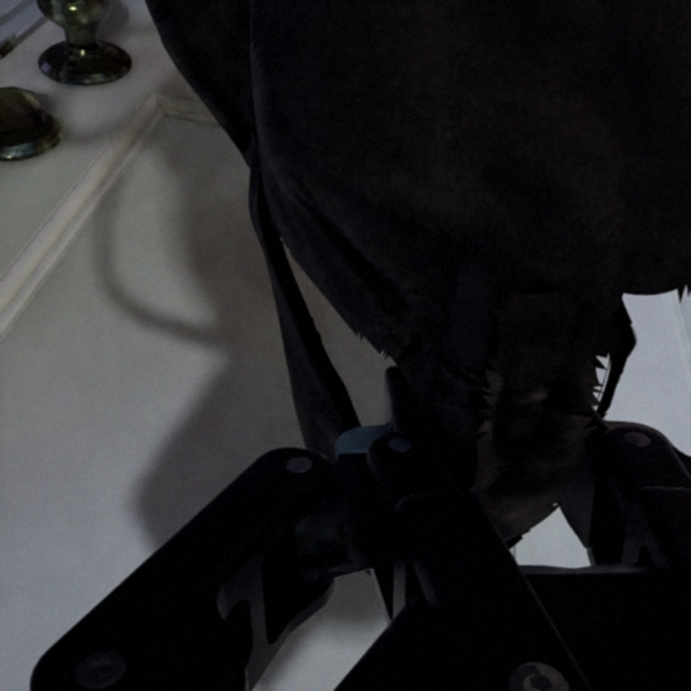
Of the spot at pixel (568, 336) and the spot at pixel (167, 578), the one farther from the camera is the spot at pixel (568, 336).
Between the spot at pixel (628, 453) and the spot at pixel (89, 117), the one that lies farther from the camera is the spot at pixel (89, 117).
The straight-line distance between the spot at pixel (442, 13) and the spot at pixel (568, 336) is 6.1 cm.
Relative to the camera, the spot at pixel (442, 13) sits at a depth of 12.0 cm.
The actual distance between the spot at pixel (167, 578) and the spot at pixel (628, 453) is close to 7.9 cm.
